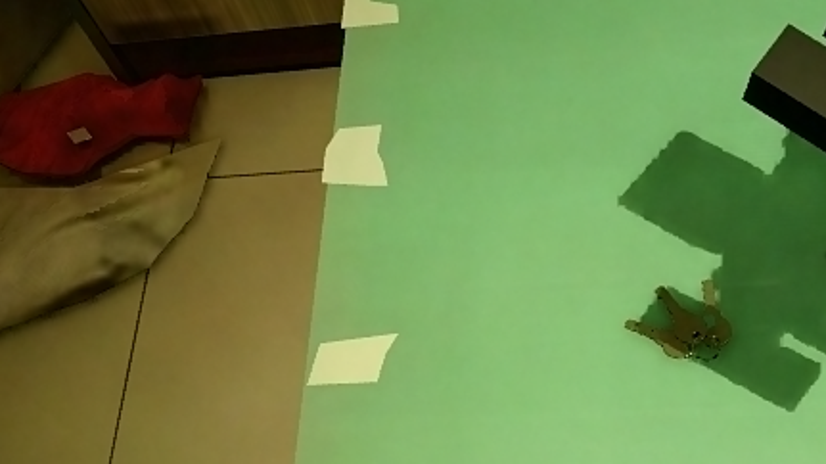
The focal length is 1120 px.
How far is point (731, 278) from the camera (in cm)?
65.2
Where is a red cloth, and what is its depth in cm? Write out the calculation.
Position in the image: (75, 123)
Endpoints: (84, 72), (105, 155)
Span in the image = √((105 − 84)² + (155 − 72)²) = 86 px
Real span ≈ 11.4 cm
Distance = focal length × real span / span in the image = 1120 × 11.4 / 86 = 148.5 cm
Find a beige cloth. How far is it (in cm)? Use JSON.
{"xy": [91, 227], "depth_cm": 144.2}
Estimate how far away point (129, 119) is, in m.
1.493
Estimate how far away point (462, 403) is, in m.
0.655
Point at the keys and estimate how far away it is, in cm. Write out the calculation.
Position in the image: (675, 340)
Endpoints: (657, 296), (727, 342)
Span in the image = √((727 − 657)² + (342 − 296)²) = 84 px
Real span ≈ 4.9 cm
Distance = focal length × real span / span in the image = 1120 × 4.9 / 84 = 65.3 cm
